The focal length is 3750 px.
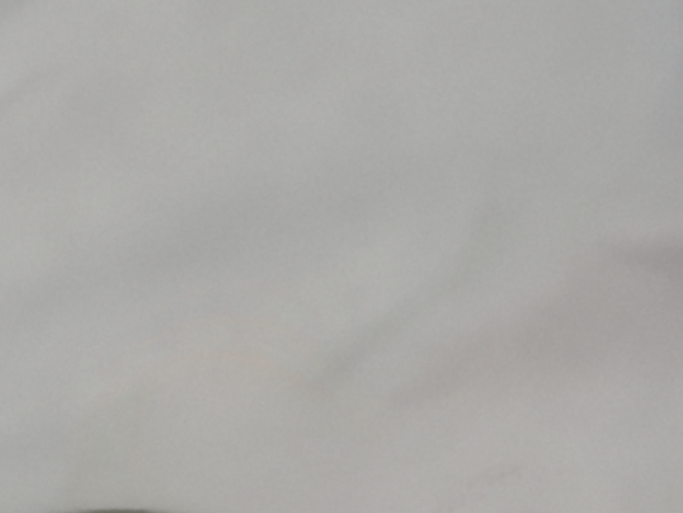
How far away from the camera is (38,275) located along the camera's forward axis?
899 millimetres

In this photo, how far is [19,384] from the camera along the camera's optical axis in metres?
0.89

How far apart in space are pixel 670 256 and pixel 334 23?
10.8 cm

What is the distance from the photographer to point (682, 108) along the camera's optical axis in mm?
881

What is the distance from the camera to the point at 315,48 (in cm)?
91.0

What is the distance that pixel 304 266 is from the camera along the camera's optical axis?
2.901ft

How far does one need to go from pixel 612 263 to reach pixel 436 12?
8.3 cm

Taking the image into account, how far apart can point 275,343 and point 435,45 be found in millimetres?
85

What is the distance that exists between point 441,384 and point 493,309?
0.85 inches

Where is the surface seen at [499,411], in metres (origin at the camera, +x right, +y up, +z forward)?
(0.036, -0.035, 0.856)

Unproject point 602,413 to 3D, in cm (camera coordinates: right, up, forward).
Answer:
(5.9, -3.6, 85.1)

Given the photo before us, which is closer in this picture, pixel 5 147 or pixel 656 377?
pixel 656 377

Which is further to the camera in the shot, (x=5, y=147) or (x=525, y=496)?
(x=5, y=147)

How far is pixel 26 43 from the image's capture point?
929mm

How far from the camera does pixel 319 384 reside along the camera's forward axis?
2.853ft

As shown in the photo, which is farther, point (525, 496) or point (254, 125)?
point (254, 125)

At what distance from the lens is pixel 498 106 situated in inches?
35.11

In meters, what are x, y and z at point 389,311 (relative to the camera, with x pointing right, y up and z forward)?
(0.011, -0.013, 0.874)

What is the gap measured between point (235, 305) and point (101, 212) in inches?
1.75

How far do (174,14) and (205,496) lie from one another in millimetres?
130

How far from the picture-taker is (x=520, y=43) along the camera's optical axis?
0.90m
